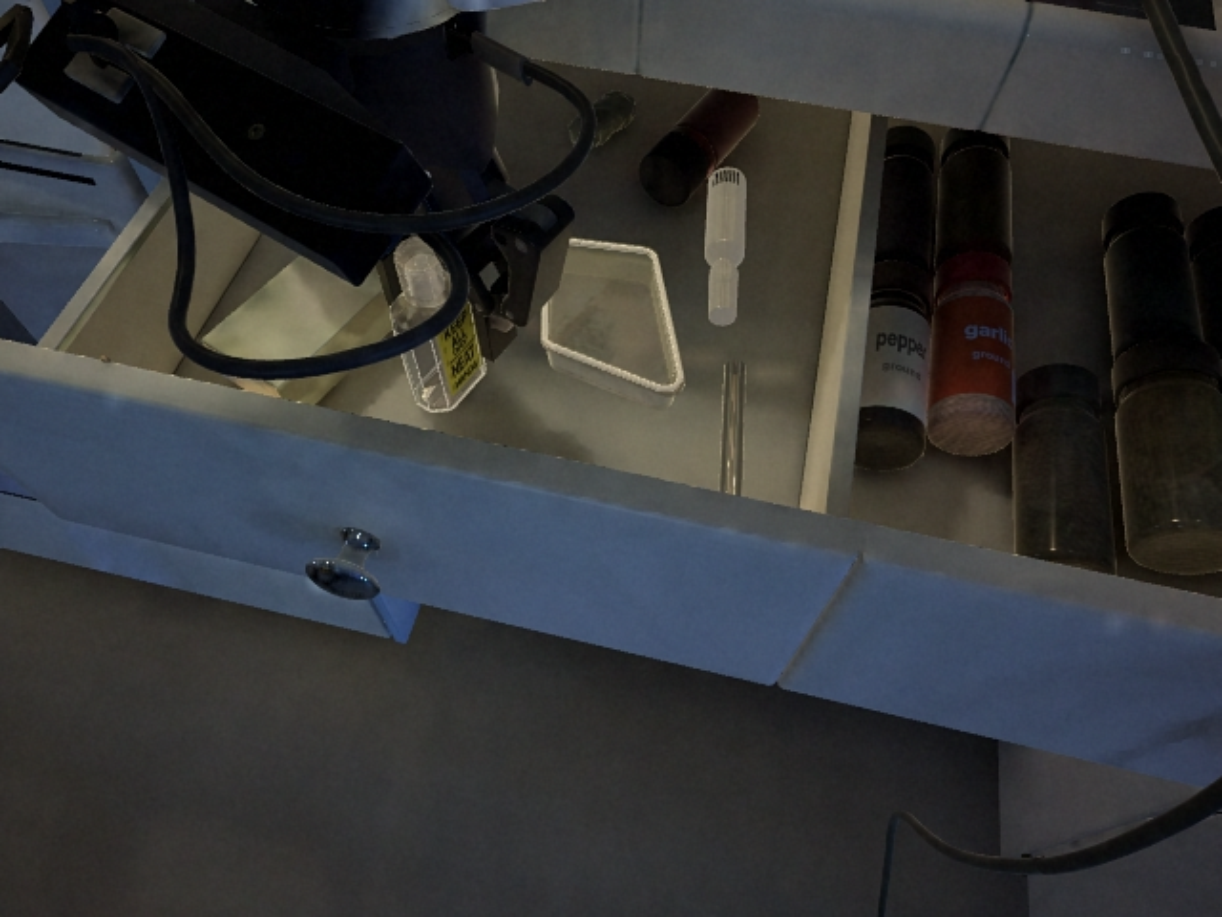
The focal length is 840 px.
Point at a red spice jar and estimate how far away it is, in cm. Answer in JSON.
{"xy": [976, 421], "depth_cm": 41.8}
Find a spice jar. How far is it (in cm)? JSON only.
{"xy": [1159, 285], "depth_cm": 45.6}
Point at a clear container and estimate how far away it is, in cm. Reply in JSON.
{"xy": [611, 341], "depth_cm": 45.4}
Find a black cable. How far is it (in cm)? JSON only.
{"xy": [1154, 10], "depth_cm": 31.6}
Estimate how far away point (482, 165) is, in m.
0.320
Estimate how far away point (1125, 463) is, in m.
0.417
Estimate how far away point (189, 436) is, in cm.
31.3
